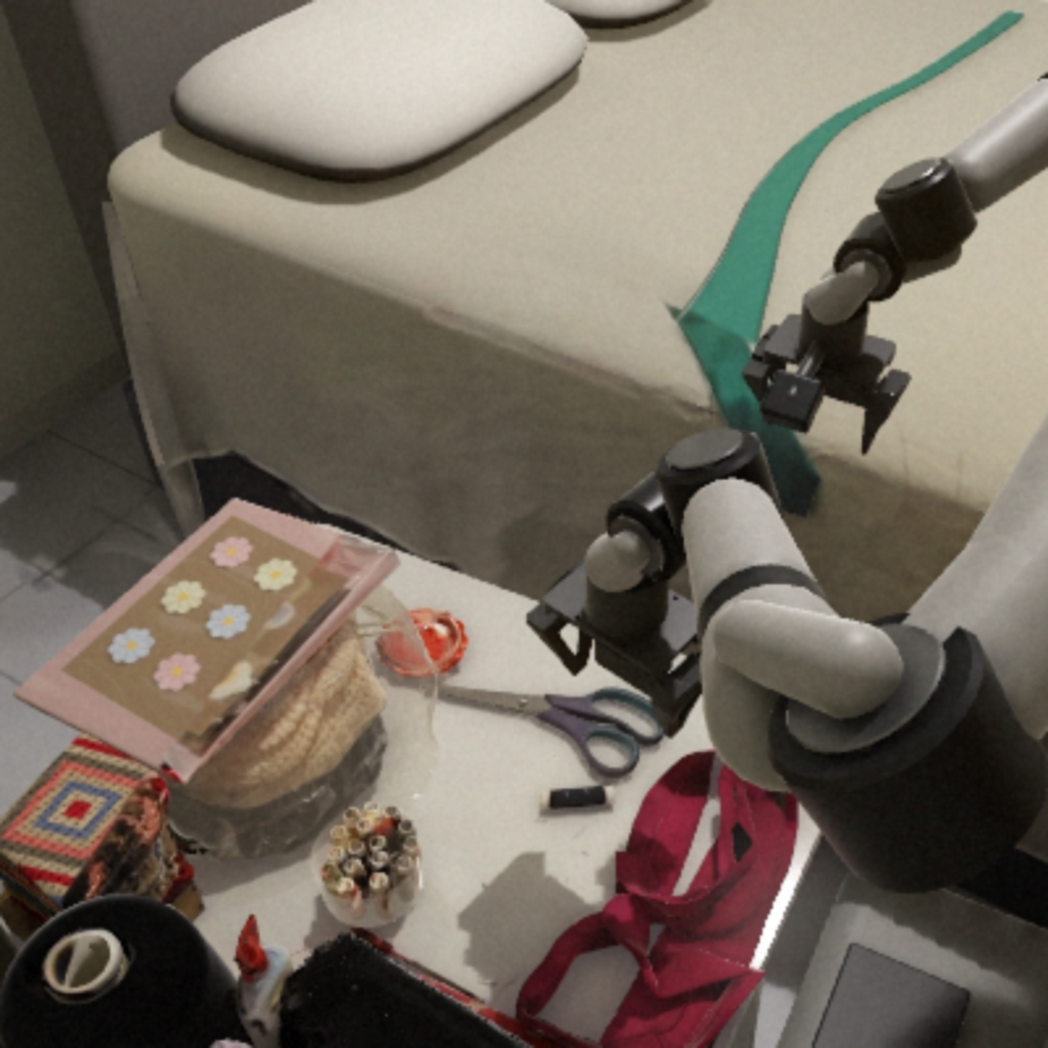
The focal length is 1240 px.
Q1. Measure longest side of the pink flowered packet seen at (171, 698). Give it in mm.
A1. 248 mm

Q2. Seen from the camera, which is farther off, the magenta fabric seen at (679, 962) or the teal fabric strip seen at (742, 273)?
A2. The teal fabric strip

Q3. Work out how far the pink flowered packet seen at (171, 698) is from the camera's viewpoint. Give it in mm.
A3. 930 mm

